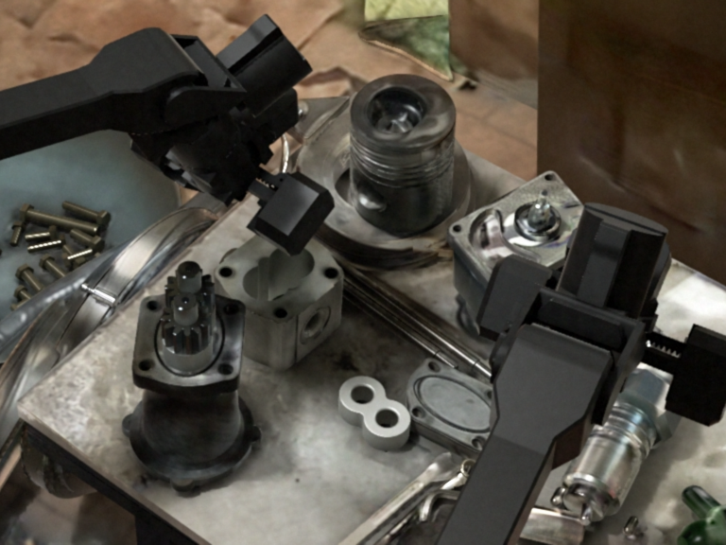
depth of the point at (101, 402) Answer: 1.74 m.
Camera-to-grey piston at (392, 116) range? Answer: 1.80 m.
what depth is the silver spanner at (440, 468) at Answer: 1.70 m.
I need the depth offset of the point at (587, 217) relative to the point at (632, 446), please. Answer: -0.41 m.
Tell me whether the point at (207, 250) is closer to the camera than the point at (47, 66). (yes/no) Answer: Yes.
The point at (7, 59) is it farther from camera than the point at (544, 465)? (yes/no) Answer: Yes.
